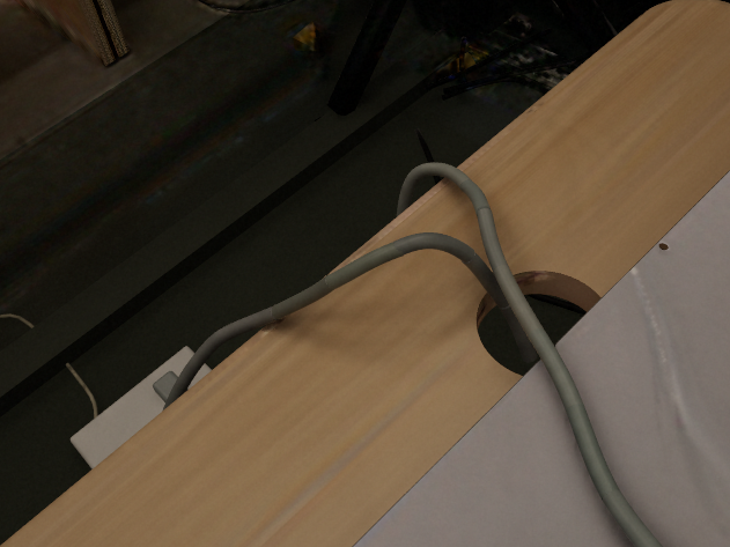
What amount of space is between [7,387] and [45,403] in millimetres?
57

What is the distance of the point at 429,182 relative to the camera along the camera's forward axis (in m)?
1.313

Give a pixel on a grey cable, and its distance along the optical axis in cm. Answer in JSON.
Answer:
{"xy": [456, 248], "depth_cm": 34.8}

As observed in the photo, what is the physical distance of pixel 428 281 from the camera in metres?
0.394

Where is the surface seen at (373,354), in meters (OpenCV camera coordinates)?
(0.003, 0.037, 0.372)

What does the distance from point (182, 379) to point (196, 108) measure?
1.154 meters

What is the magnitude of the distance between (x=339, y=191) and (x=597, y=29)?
0.467 meters

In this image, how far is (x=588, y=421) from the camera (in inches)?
12.10

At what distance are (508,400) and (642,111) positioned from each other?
210mm

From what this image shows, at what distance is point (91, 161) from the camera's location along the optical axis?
1419 mm

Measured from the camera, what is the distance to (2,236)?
132.5 cm

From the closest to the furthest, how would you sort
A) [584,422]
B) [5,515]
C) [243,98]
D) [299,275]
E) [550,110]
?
1. [584,422]
2. [550,110]
3. [5,515]
4. [299,275]
5. [243,98]

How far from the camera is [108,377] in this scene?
1137mm

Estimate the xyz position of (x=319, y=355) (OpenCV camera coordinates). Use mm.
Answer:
(-21, 38, 374)

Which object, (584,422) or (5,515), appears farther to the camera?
(5,515)

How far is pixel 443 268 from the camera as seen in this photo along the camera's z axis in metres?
0.398

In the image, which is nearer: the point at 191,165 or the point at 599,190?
the point at 599,190

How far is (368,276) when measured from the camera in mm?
399
